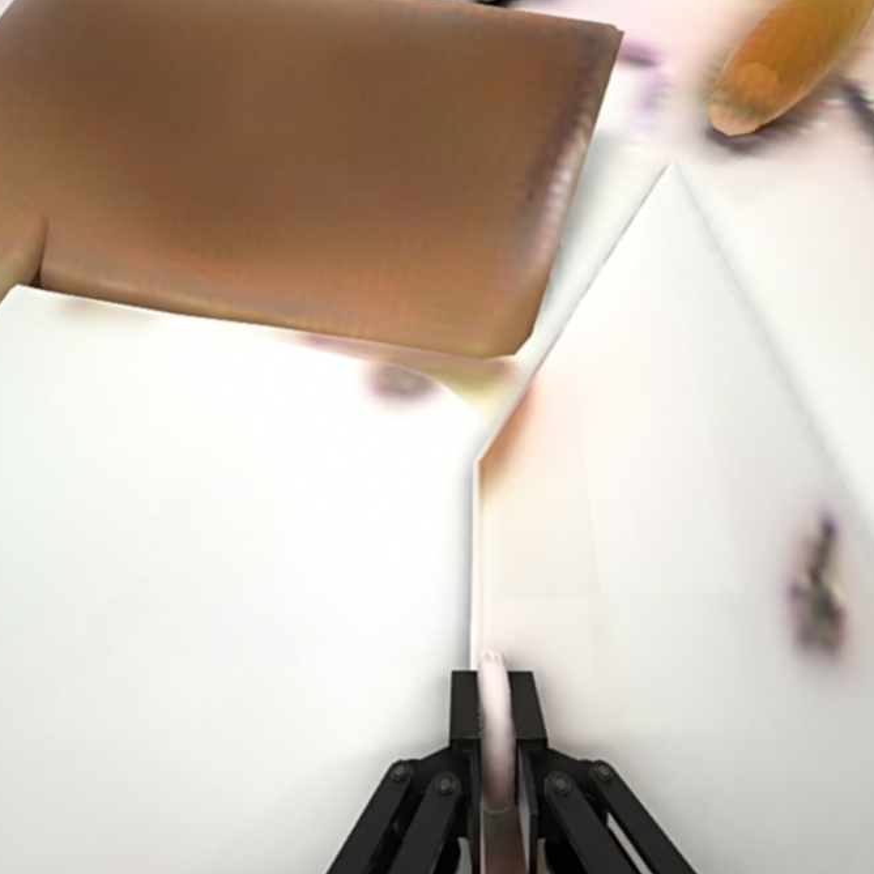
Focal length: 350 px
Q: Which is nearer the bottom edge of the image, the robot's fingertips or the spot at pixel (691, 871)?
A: the spot at pixel (691, 871)
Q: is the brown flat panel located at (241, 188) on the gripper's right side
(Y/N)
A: N
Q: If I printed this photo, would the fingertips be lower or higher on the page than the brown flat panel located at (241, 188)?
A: lower
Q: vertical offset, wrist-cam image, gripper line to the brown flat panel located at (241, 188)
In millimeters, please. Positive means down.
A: -180
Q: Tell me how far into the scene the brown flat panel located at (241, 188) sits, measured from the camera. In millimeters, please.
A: 160
